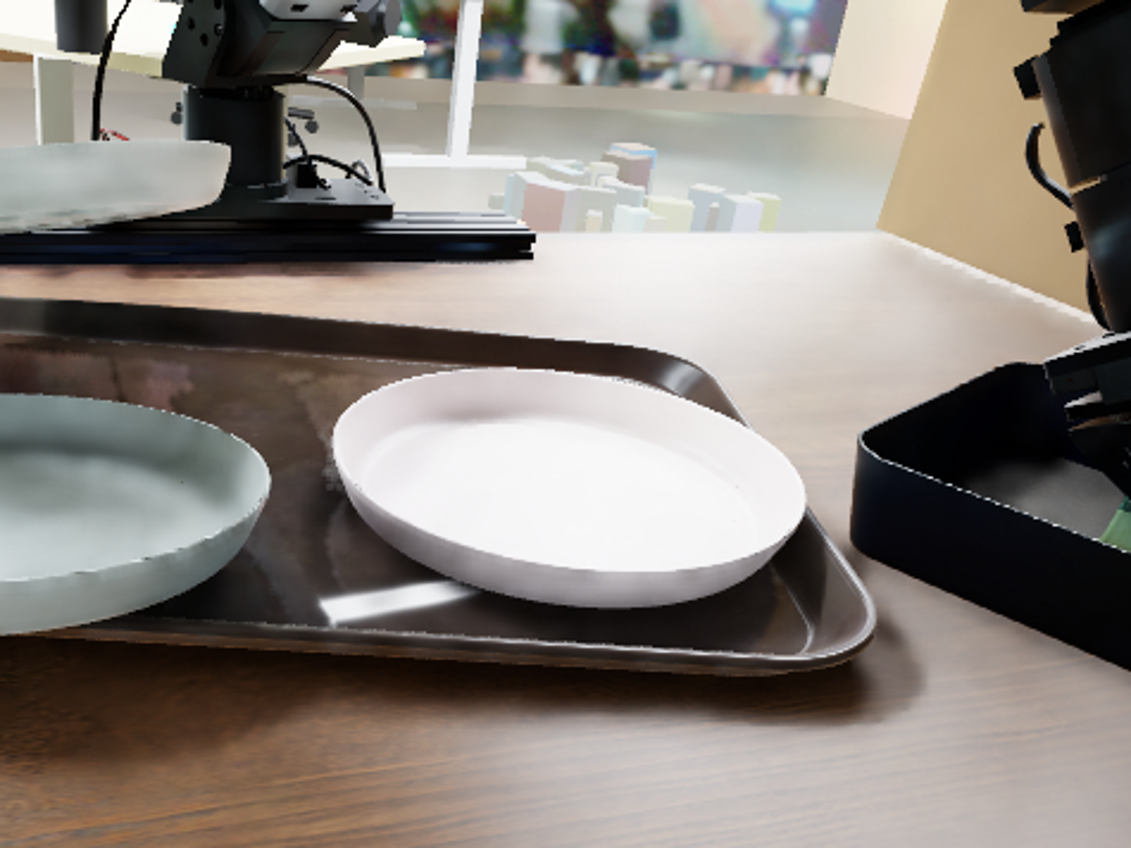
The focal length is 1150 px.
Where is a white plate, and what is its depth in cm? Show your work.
Pixel: (686, 513)
Opposite edges: (336, 460), (802, 518)
Span in the image = √((802 - 336)² + (518 - 460)²) = 470 px
True span ≈ 18.3 cm
Depth = focal length × true span / span in the image = 1150 × 18.3 / 470 = 44.8 cm
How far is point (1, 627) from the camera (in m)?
0.318
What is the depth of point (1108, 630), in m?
0.396
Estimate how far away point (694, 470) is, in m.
0.499
